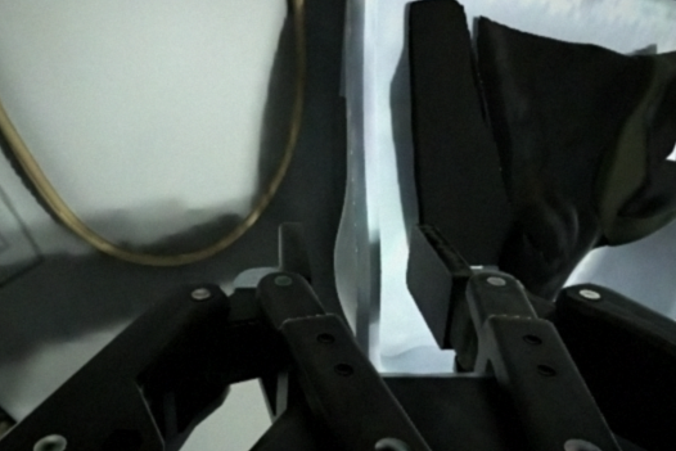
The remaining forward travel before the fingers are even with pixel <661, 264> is eleven centimetres.
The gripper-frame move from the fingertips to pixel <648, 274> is eighteen centimetres right, seven centimetres down and eleven centimetres forward.
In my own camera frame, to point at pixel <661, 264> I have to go down.
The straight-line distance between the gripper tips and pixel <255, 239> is four centimetres.
